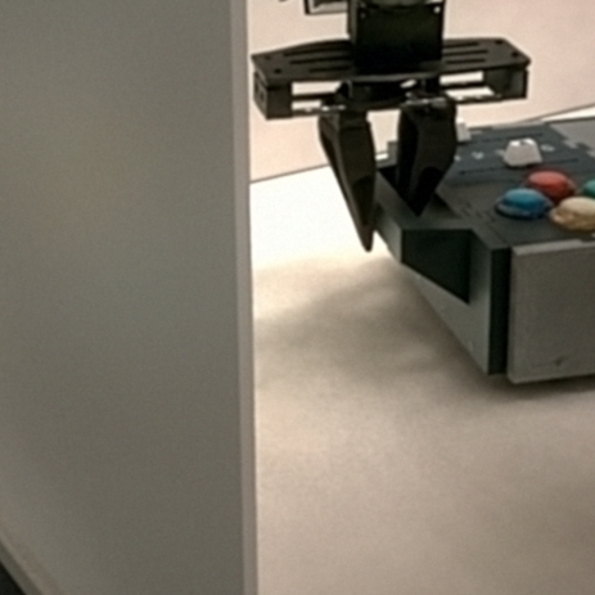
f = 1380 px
Query: How far does the camera sit from the spot at column 563, row 303 (centimetres)?
Result: 73.4
Query: Depth reading at the spot at column 378, row 388 (centimetres)?
Result: 76.8
Query: Which is at a greater distance from the camera, the spot at column 461, row 582 or the spot at column 545, row 181?
Result: spot at column 545, row 181
Query: Estimate depth: the spot at column 361, row 436. I need it in centimetres.
Result: 72.0
Query: What is the depth value of the spot at column 472, row 84 (centimetres)?
Result: 79.6
Query: How far is it from the spot at column 461, row 582 over to the spot at column 472, row 84 (centimetres)?
Result: 31.5
Query: depth from camera for the spot at column 426, row 423
I need it in centimetres.
Result: 73.1
